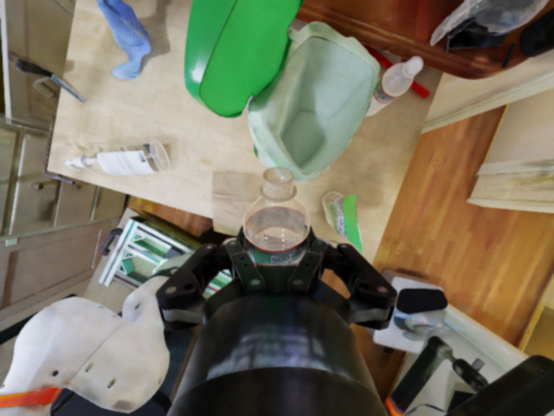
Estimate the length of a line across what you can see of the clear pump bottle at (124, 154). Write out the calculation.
Real size ≈ 9.5 cm
Edge pixels: (124, 141), (125, 175)
Size in the image = √((125 − 124)² + (175 − 141)²) = 34 px
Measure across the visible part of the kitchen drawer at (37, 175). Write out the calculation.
Real size ≈ 45.7 cm
Edge pixels: (29, 231), (44, 137)
Size in the image = √((44 − 29)² + (231 − 137)²) = 95 px
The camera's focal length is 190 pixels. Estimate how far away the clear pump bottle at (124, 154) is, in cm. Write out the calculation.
Depth = focal length × real size / size in the image = 190 × 9.5 / 34 = 53.1 cm
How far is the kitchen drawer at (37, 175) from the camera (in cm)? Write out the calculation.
Depth = focal length × real size / size in the image = 190 × 45.7 / 95 = 91.4 cm
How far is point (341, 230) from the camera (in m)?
0.442
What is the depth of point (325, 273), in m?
1.556
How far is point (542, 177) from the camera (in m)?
1.128
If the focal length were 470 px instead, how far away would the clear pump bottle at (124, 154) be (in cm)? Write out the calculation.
Depth = focal length × real size / size in the image = 470 × 9.5 / 34 = 131.3 cm
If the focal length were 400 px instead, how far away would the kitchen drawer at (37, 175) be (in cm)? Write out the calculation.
Depth = focal length × real size / size in the image = 400 × 45.7 / 95 = 192.4 cm
